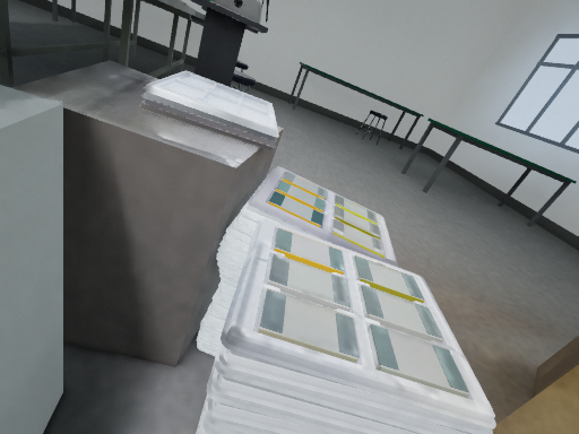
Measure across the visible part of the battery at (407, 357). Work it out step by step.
True size ~ 12.2 cm
Opposite edges: (370, 345), (461, 375)
Apparent size = sqrt((461 - 370)**2 + (375 - 345)**2) = 96 px
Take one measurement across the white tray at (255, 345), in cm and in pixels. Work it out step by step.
True size ~ 32.8 cm
Opposite edges: (238, 281), (463, 354)
Apparent size = sqrt((463 - 238)**2 + (354 - 281)**2) = 237 px
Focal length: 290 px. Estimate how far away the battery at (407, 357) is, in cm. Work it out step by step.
Distance = focal length * true size / apparent size = 290 * 12.2 / 96 = 36.9 cm
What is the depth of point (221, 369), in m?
0.304
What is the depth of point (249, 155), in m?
0.536
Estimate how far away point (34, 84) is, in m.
0.452
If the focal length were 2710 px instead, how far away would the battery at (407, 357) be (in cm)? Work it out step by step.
Distance = focal length * true size / apparent size = 2710 * 12.2 / 96 = 344.4 cm
